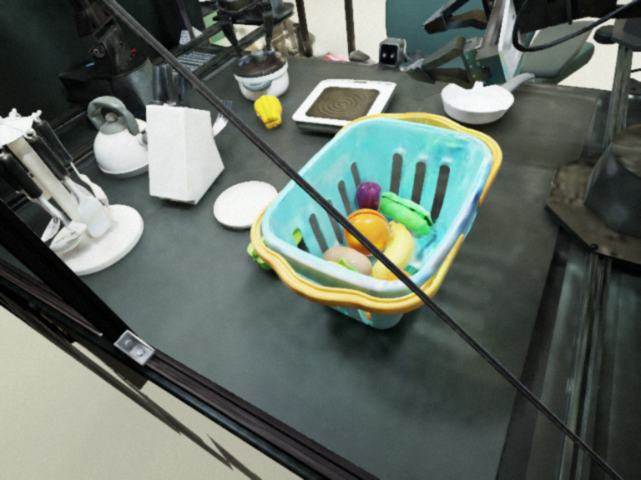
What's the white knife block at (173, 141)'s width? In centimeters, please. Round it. 11
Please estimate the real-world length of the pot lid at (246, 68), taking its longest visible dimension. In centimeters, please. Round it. 11
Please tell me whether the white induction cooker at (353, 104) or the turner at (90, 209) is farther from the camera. white induction cooker
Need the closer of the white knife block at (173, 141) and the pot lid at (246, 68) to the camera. white knife block
